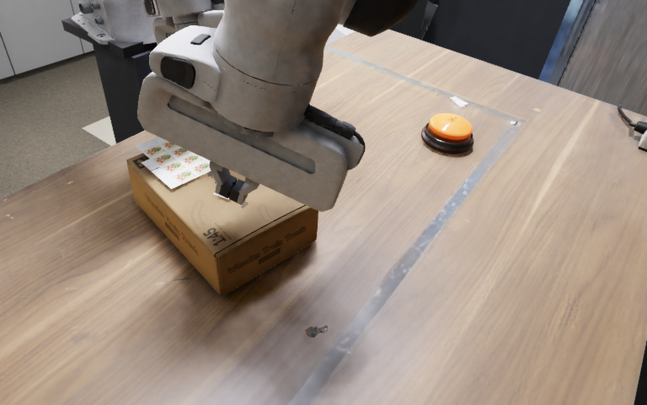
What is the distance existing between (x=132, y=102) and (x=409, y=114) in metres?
0.61

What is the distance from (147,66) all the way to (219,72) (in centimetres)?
72.0

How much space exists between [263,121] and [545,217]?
0.49 metres

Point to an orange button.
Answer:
(457, 138)

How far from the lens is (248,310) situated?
0.52 meters

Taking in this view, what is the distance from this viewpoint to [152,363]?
1.504 feet

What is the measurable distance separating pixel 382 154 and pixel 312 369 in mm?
398

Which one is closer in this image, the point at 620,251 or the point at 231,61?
the point at 231,61

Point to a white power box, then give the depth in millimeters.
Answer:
(639,129), 861 millimeters

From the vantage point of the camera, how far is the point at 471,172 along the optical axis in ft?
2.46

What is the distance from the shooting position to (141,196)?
0.59 metres

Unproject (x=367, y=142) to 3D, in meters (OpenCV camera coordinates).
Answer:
(0.074, -0.101, 0.790)

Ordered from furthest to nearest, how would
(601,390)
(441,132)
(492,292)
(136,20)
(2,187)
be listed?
(2,187) > (136,20) > (441,132) > (492,292) > (601,390)

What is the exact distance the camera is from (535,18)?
2025 millimetres

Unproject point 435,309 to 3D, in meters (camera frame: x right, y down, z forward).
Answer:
(0.128, 0.121, 0.538)

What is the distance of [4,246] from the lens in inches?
21.75

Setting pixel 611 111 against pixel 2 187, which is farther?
pixel 2 187

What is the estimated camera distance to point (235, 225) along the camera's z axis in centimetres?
51.0

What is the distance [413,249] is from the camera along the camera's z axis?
0.61m
